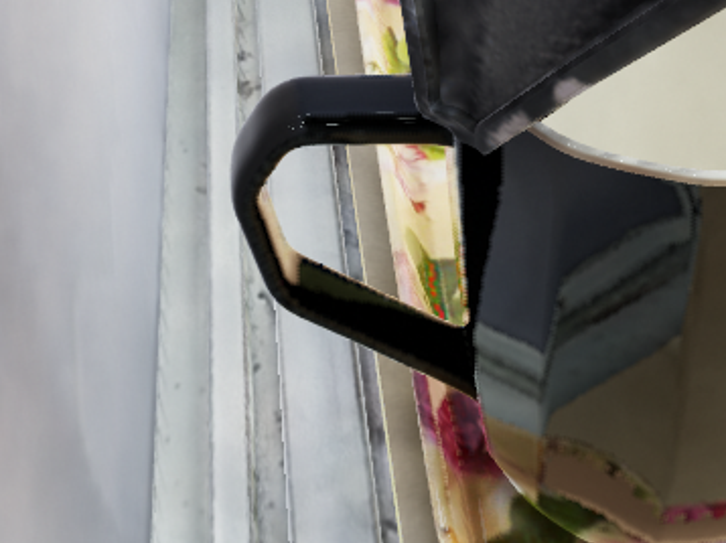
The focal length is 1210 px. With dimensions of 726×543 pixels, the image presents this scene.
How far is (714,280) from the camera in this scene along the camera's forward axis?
0.18 m

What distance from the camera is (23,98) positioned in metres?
0.24

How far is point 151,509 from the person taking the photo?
33.6cm

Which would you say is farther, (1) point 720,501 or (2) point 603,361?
(1) point 720,501

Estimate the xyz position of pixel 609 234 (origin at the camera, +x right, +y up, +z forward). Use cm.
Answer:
(3.5, 0.5, 17.6)

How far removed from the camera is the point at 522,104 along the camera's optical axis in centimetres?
14.8

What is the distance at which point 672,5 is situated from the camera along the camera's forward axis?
0.11 m

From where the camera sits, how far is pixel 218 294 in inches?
13.58

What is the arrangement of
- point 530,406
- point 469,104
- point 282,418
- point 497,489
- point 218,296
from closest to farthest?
1. point 469,104
2. point 530,406
3. point 497,489
4. point 282,418
5. point 218,296

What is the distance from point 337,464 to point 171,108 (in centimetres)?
20.4

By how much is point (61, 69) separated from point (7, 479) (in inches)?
4.50

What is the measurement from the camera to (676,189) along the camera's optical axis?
0.545ft

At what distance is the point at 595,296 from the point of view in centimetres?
18.7

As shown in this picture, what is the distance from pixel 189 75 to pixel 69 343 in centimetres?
23.7

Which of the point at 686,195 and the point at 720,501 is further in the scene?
the point at 720,501

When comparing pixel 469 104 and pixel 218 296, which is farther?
pixel 218 296

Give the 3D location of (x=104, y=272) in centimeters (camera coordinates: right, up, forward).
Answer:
(-6.5, 0.0, 30.3)

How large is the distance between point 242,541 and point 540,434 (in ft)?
0.31

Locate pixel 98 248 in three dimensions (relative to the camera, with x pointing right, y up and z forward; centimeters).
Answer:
(-6.6, 0.6, 29.8)

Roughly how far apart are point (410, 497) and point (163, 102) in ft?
0.78

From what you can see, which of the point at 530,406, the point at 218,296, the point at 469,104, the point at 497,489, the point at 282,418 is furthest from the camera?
the point at 218,296

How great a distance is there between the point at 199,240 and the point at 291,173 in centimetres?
4.5

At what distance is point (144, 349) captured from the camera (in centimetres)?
35.5
